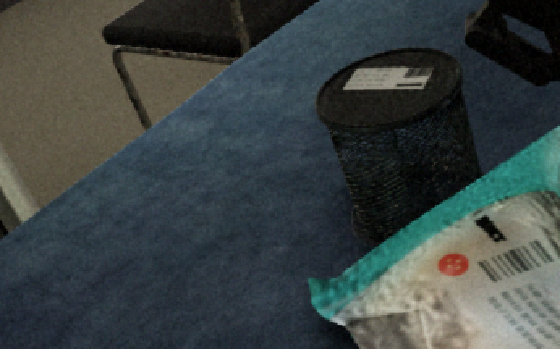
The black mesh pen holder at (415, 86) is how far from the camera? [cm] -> 43.9
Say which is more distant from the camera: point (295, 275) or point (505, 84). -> point (505, 84)
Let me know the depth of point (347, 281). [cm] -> 42.3
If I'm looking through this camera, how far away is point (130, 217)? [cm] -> 59.4
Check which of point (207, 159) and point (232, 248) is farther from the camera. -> point (207, 159)
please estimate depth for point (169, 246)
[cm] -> 54.8
